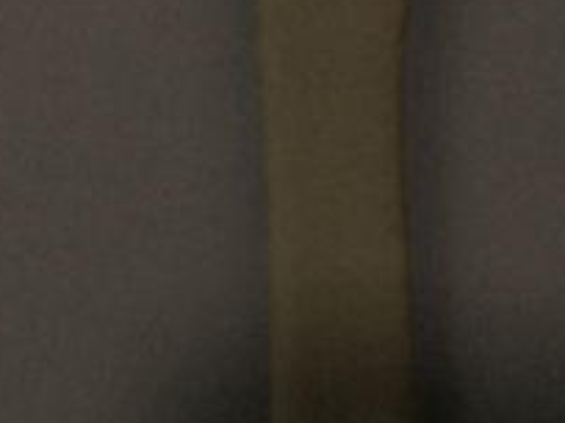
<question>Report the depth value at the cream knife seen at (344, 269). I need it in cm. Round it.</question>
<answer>~11 cm</answer>
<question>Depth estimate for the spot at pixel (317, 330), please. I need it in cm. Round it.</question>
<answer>~11 cm</answer>
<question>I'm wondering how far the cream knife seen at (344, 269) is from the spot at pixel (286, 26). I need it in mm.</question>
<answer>~17 mm</answer>
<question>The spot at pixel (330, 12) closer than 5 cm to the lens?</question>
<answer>no</answer>
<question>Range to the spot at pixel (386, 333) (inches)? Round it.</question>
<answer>~4 in</answer>
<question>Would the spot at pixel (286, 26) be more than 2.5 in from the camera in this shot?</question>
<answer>yes</answer>
